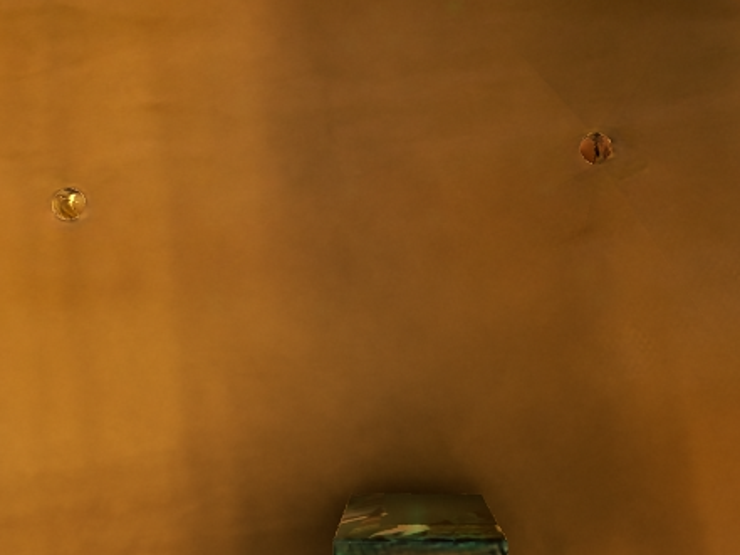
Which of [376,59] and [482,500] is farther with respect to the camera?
[376,59]

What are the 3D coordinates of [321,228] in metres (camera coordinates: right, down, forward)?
(-0.013, -0.014, 0.122)

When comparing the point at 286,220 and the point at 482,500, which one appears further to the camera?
the point at 286,220

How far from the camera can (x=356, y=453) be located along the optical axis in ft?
0.362

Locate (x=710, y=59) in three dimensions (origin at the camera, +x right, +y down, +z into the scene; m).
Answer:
(0.105, -0.066, 0.117)

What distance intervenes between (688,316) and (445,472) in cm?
8.4

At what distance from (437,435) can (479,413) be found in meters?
0.014

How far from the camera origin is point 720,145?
11.3 cm

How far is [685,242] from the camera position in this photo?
110 mm

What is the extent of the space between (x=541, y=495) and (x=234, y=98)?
148 mm

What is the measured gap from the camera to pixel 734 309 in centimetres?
10.5

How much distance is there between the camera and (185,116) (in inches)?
5.17

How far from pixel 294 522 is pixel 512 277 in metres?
0.094

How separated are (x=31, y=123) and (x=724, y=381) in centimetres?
22.0

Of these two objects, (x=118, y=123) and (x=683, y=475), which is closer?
(x=683, y=475)

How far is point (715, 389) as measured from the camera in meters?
0.102

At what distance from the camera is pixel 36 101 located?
0.449ft

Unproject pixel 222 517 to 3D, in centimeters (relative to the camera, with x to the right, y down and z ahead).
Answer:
(-4.1, 6.8, 11.2)

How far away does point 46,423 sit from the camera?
0.397 feet

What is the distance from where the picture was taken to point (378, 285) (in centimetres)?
11.7

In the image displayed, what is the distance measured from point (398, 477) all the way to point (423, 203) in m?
0.080
